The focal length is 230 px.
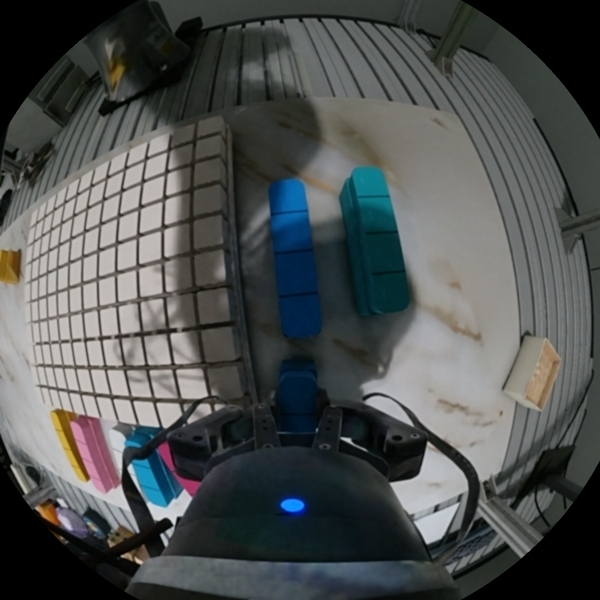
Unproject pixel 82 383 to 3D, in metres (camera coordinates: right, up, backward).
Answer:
(-0.257, -0.098, -0.179)

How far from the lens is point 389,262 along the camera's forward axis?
0.555ft

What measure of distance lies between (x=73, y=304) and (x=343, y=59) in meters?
0.572

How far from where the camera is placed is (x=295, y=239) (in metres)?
0.170

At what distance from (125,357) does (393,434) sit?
23.4 centimetres

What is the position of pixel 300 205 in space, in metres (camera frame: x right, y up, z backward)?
(0.000, 0.073, -0.171)

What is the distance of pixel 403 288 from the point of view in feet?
0.551

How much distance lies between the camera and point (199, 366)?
0.186 metres

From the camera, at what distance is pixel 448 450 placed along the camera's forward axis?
8.5cm

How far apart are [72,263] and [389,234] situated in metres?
0.349

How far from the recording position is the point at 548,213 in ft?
0.782

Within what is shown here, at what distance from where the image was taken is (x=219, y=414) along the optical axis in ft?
0.420

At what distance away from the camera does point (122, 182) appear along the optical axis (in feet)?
0.625

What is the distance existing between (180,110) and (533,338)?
614mm

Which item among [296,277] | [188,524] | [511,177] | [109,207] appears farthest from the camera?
[511,177]

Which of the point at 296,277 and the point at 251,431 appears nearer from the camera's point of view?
the point at 251,431

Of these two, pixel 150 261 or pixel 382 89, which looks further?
pixel 382 89
